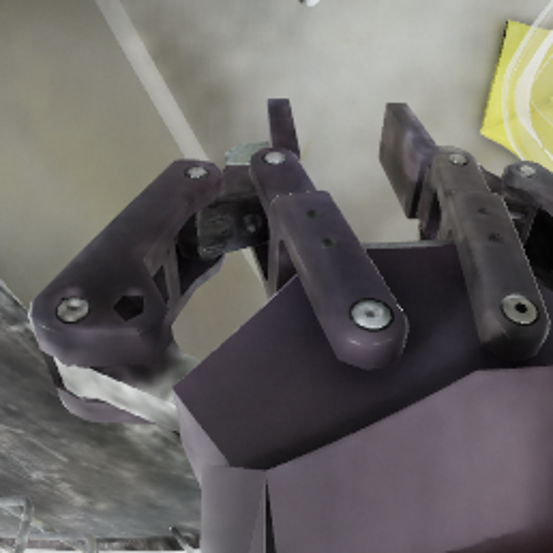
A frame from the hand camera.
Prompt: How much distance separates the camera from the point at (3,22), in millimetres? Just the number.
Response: 220

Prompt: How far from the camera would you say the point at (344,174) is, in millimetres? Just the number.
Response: 401

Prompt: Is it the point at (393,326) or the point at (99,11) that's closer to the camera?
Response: point at (393,326)

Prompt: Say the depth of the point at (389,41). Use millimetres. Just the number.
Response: 329

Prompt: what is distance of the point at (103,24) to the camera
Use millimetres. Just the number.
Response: 308

